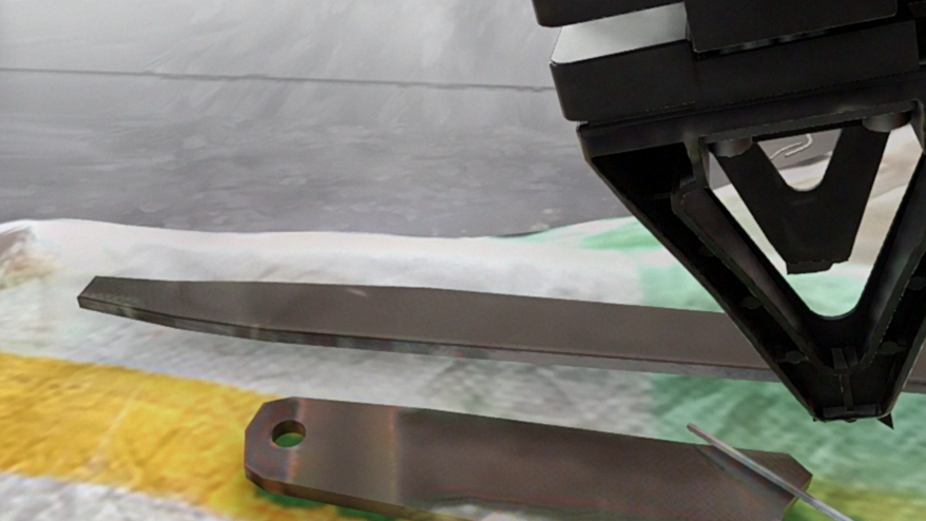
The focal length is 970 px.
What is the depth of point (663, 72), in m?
0.13
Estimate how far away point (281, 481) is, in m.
0.23
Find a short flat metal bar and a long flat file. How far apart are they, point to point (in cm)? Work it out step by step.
Short flat metal bar: pixel (444, 469), depth ≈ 23.8 cm
Long flat file: pixel (428, 324), depth ≈ 28.0 cm
Difference in the image plane ≈ 2.9 cm
Depth difference = 28.0 - 23.8 = 4.2 cm
Total distance = √(difference in the image plane² + depth difference²) = √(2.9² + 4.2²) = 5.1 cm
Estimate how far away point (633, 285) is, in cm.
30.8
